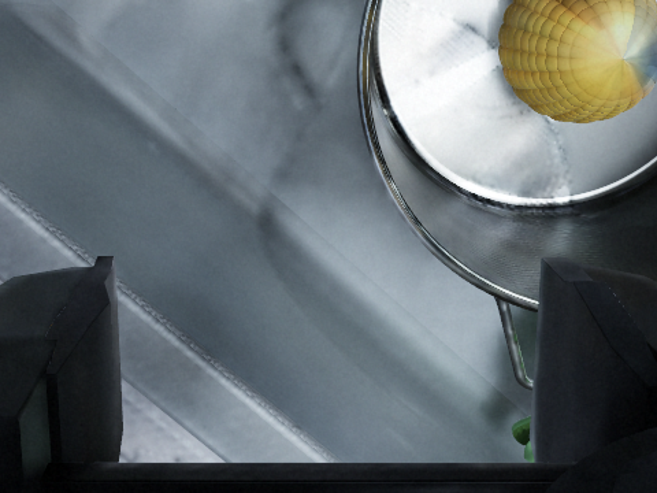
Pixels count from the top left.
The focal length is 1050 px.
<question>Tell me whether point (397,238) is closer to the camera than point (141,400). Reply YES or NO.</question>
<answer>NO</answer>
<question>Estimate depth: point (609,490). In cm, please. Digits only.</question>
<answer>7.3</answer>
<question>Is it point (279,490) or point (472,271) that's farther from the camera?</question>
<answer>point (472,271)</answer>
